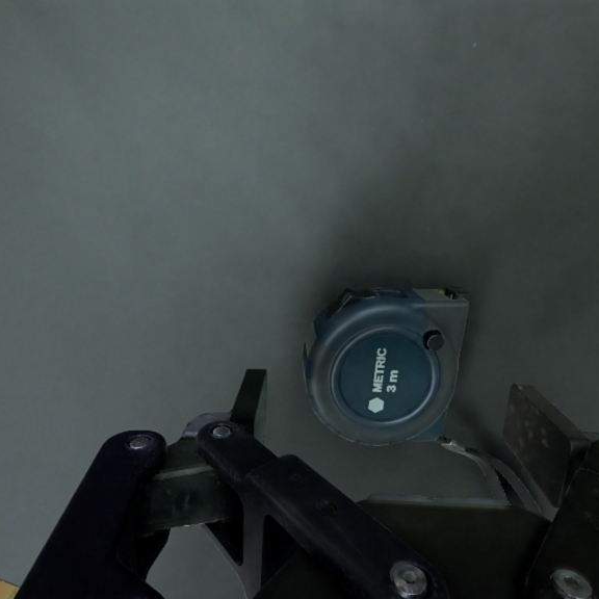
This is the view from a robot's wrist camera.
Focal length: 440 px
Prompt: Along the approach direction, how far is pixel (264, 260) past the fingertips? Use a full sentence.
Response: The remaining forward travel before the fingers are even with pixel (264, 260) is 30 mm.

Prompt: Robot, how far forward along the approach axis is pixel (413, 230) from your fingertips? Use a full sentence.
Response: The remaining forward travel before the fingers are even with pixel (413, 230) is 30 mm.

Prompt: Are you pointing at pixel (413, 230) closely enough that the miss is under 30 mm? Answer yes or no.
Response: no

